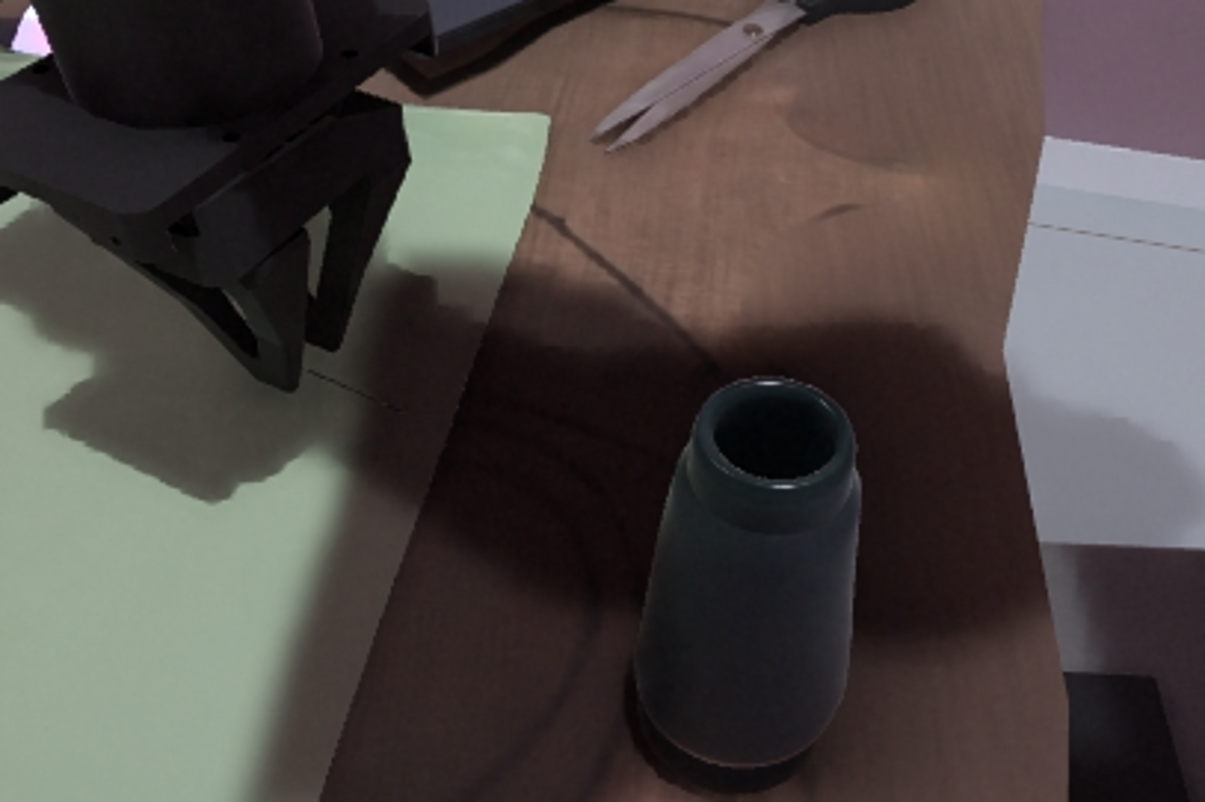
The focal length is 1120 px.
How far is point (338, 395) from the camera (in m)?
0.34
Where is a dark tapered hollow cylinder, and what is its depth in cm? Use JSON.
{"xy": [771, 501], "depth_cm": 19.1}
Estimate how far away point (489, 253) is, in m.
0.39
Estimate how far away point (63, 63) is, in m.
0.24
